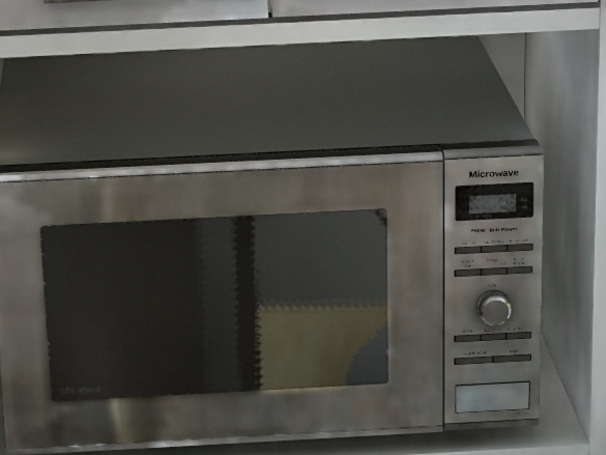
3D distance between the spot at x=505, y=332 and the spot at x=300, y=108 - 0.9 feet.
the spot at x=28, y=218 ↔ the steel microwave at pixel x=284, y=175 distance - 0.7 feet.
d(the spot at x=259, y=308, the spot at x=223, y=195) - 0.4 feet.
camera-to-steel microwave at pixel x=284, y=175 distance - 6.3 feet.
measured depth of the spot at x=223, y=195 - 6.3 feet.
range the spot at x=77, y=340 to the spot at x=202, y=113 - 0.8 feet.
